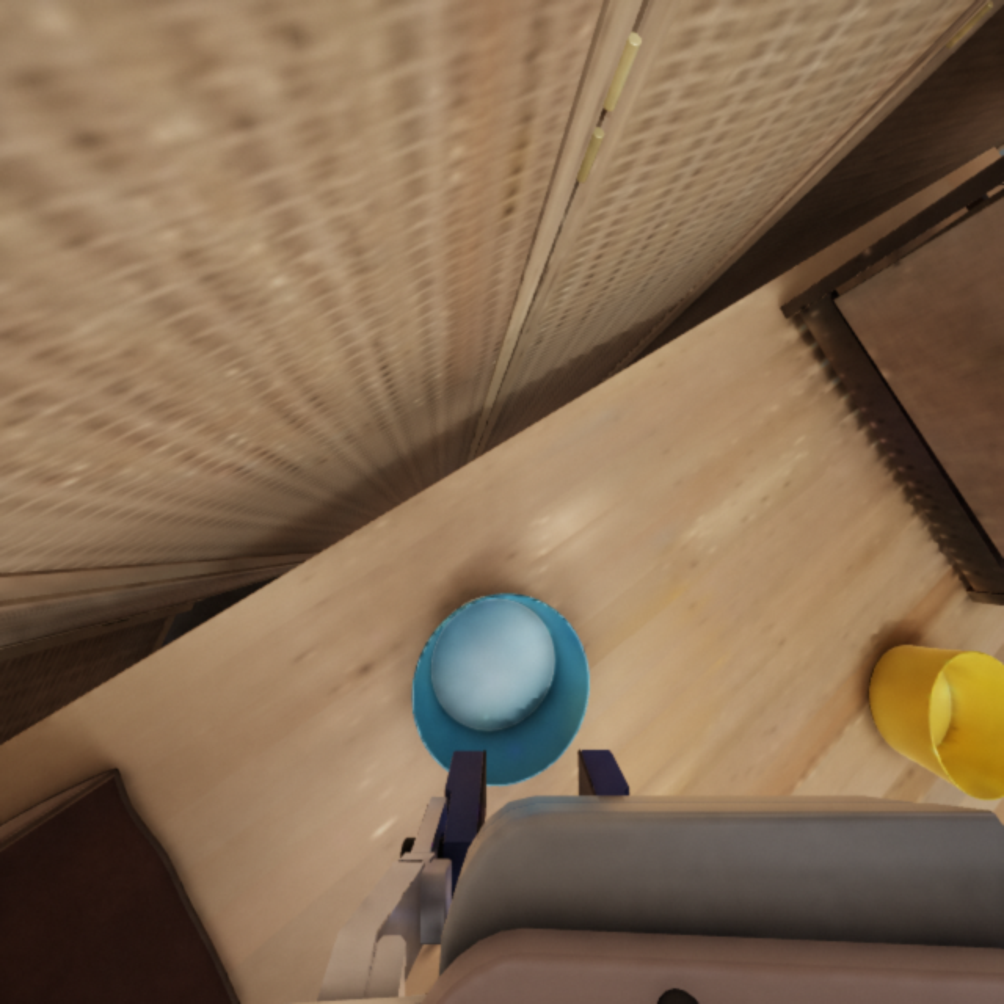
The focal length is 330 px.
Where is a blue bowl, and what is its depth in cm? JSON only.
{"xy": [479, 702], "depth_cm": 24.6}
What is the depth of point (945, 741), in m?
0.315
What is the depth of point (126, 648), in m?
0.722
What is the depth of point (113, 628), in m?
0.671
